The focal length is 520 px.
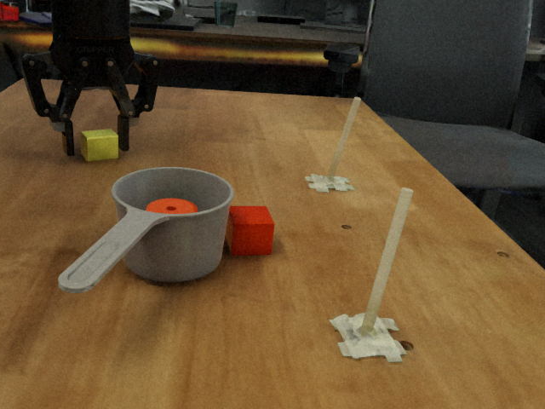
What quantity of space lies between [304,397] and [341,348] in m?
0.047

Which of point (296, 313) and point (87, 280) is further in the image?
point (296, 313)

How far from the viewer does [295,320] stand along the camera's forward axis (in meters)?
0.339

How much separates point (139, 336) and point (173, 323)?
0.023 m

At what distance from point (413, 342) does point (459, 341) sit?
32mm

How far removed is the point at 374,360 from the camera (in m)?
0.313

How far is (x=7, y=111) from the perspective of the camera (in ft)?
2.293

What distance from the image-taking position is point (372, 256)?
1.400 feet

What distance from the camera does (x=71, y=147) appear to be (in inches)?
21.09

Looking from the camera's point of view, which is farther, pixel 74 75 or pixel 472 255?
pixel 74 75

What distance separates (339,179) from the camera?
0.570m

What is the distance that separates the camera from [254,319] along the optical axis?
0.337 m

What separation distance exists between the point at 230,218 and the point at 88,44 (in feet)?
0.809

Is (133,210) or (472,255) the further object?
(472,255)

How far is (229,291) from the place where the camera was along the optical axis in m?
0.362

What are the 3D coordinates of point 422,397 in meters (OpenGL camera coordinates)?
(0.083, -0.107, -0.289)

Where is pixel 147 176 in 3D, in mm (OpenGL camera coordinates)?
(-97, 21, -397)
